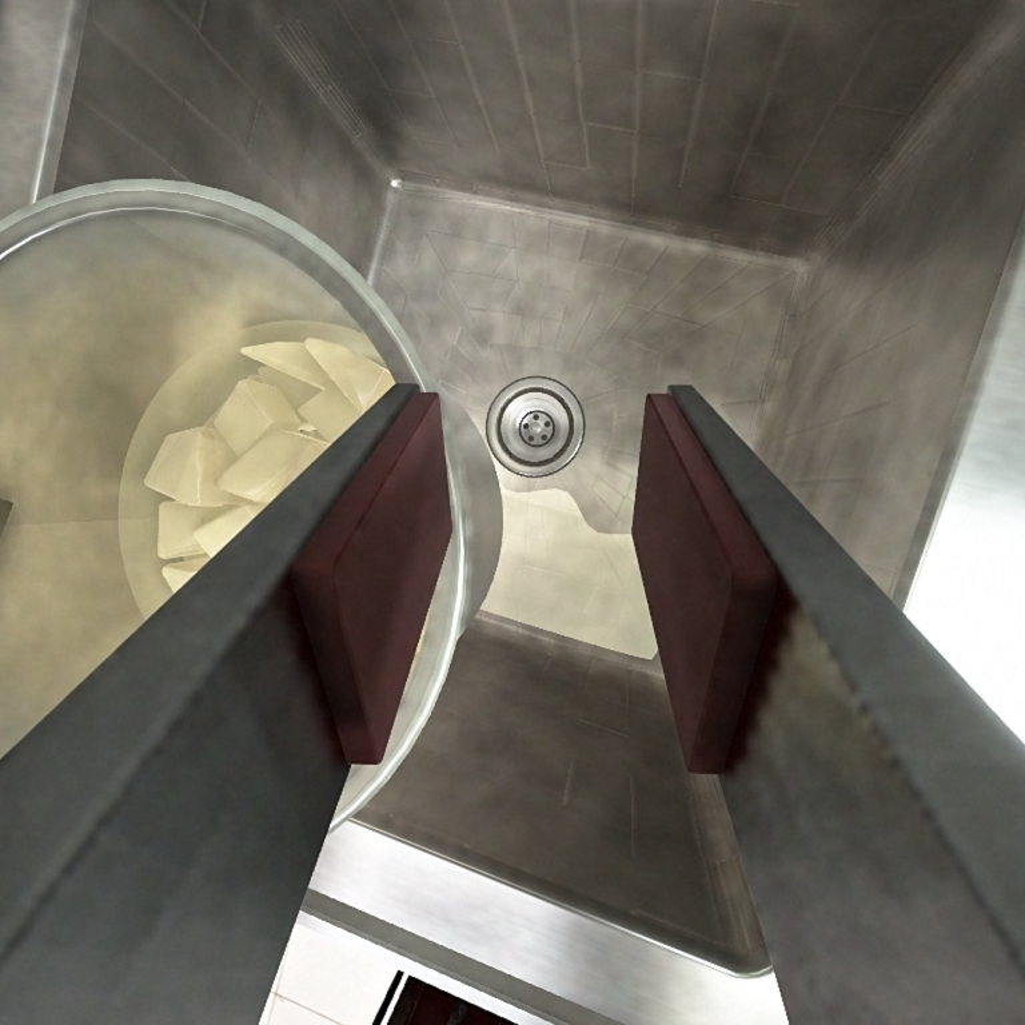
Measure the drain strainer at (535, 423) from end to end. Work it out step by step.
True size ≈ 8.1 cm
Edges: (535, 392), (535, 461)
Size in pixels = 461 - 392 = 69 px
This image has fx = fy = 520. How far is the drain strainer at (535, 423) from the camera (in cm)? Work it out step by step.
Depth = focal length × true size / size in pixels = 520 × 8.1 / 69 = 61.0 cm
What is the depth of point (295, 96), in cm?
46.4
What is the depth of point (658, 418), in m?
0.064
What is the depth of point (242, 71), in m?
0.409
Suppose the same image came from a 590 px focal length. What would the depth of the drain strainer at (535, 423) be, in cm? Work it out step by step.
Depth = focal length × true size / size in pixels = 590 × 8.1 / 69 = 69.3 cm
